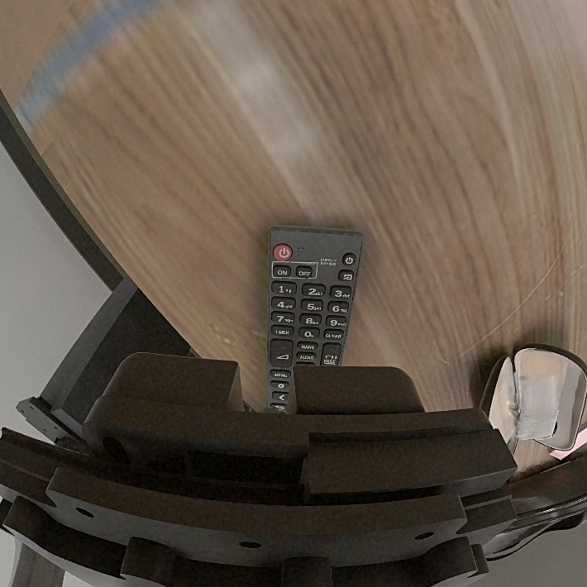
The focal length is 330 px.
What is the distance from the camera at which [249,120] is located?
0.126 metres

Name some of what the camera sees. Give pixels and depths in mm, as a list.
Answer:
- grey cloth (532, 369): 189 mm

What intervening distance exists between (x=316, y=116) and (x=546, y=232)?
14.1cm

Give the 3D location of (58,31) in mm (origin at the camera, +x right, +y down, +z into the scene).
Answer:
(-115, -128, 94)

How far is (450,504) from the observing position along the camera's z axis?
0.095 feet

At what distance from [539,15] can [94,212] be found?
0.818 feet

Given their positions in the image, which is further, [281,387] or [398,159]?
[281,387]

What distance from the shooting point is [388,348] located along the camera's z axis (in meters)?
0.199

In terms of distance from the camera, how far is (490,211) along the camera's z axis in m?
0.142

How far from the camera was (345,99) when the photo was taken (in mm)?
119

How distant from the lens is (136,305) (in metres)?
0.471

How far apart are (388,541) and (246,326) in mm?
170

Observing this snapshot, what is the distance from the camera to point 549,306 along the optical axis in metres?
0.174

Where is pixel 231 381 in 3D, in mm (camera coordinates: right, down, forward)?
(-9, 13, 47)

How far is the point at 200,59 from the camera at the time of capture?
0.110 m

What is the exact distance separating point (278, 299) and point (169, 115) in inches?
4.00

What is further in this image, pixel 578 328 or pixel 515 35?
pixel 578 328

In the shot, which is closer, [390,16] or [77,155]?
[390,16]
